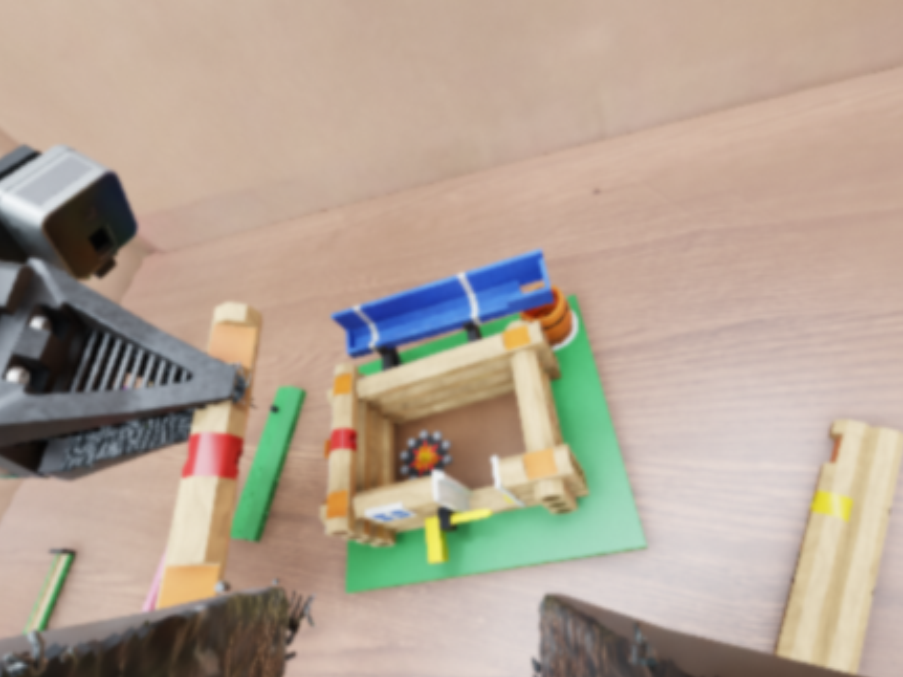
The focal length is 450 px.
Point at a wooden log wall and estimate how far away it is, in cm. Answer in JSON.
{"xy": [828, 564], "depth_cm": 26.2}
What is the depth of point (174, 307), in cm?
74.9
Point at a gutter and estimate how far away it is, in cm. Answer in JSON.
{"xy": [495, 281], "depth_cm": 37.0}
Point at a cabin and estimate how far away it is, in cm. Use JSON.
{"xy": [535, 455], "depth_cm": 30.5}
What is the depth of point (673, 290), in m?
0.399
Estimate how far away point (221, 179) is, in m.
0.666
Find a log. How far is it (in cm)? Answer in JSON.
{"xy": [193, 518], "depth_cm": 17.2}
